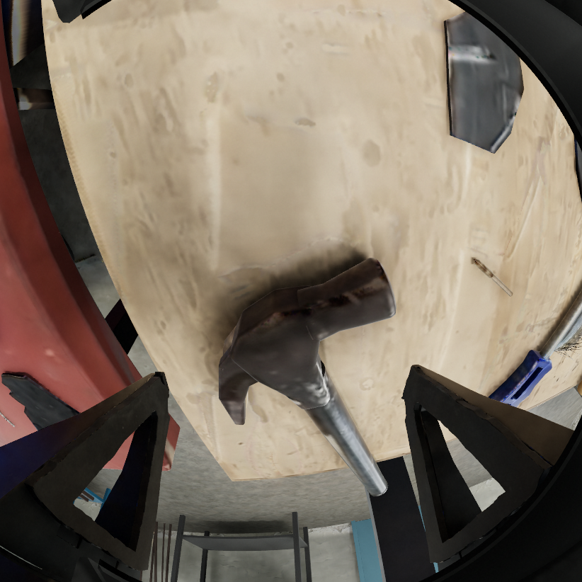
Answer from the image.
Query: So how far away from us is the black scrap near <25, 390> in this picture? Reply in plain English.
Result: The black scrap near <25, 390> appears at a camera distance of 15.5 centimetres.
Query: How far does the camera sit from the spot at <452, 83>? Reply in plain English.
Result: The distance from the camera to the spot at <452, 83> is 10.0 centimetres.
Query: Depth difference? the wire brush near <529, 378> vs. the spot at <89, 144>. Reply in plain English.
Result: The camera's distance to the wire brush near <529, 378> is greater than its distance to the spot at <89, 144> by 9.1 centimetres.
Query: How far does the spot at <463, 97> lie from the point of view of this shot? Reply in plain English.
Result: Along the camera's viewing axis, the spot at <463, 97> is 10.2 centimetres out.
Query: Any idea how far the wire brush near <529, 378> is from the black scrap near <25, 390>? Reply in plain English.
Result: Between the wire brush near <529, 378> and the black scrap near <25, 390>, the distance is 41.6 centimetres.
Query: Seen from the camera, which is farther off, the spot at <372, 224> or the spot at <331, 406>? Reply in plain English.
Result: Depth comparison of the spot at <372, 224> and the spot at <331, 406>: the farther is the spot at <331, 406>.
